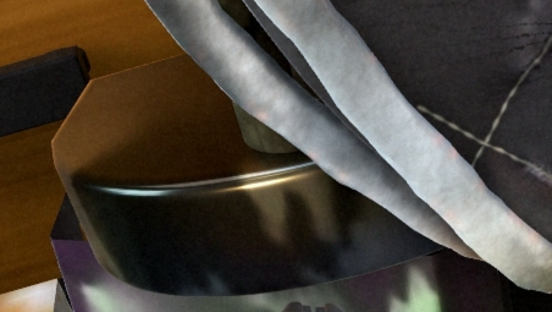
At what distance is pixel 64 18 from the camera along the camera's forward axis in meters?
1.081

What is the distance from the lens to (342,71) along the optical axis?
14.1cm

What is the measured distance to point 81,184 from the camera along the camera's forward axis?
7.11 inches

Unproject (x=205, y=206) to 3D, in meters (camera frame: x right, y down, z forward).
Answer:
(-0.013, 0.010, 0.168)

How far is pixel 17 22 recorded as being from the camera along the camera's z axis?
1.075 m

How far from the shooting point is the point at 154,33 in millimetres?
1104

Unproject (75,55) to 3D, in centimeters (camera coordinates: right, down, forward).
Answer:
(-22.0, -10.9, 98.5)

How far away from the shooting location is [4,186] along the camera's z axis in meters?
1.169

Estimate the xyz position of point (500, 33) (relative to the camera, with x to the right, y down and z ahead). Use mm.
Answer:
(36, -20, 145)

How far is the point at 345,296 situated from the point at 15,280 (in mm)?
1120

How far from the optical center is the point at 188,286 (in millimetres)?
181

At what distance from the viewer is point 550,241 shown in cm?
15.5

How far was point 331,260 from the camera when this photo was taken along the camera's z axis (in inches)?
6.77

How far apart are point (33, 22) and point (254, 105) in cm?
98.1
